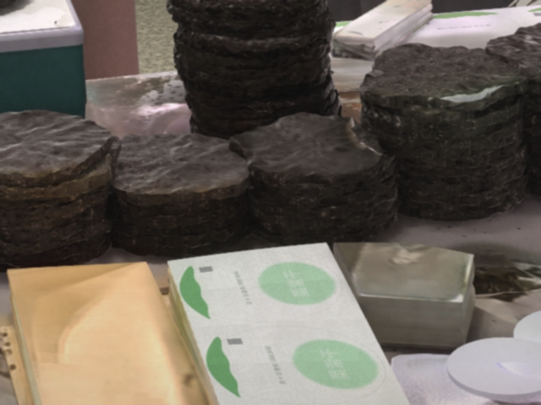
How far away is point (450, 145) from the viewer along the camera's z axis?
7.047 feet

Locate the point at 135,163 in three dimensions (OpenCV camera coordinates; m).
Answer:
(-0.156, -0.046, 2.181)

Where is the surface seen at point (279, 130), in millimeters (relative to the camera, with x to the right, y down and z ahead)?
(11, -86, 2237)

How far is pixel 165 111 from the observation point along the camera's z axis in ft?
8.400

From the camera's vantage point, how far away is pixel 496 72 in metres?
2.202

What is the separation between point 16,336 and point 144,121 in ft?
2.040

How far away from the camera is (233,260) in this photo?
2010 mm

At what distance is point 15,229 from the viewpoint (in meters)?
2.081

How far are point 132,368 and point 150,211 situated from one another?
346 mm

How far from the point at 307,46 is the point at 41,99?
33.4cm

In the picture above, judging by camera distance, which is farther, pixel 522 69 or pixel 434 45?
pixel 434 45

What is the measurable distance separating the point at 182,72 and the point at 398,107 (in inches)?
13.36

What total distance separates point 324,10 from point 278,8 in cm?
9.8

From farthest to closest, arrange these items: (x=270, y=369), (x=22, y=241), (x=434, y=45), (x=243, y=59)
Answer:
(x=434, y=45) > (x=243, y=59) > (x=22, y=241) > (x=270, y=369)

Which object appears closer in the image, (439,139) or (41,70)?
(439,139)

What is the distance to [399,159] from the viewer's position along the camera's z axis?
7.158 feet

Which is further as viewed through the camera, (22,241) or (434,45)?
(434,45)

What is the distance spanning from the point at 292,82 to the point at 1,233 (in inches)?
17.54

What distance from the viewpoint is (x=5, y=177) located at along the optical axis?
6.718ft

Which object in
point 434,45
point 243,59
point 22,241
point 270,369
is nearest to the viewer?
point 270,369

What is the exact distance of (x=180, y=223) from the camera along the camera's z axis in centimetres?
211.1

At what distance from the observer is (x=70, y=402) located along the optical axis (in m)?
1.733

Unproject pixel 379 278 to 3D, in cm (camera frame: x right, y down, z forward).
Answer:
(11.2, 7.9, 193.9)
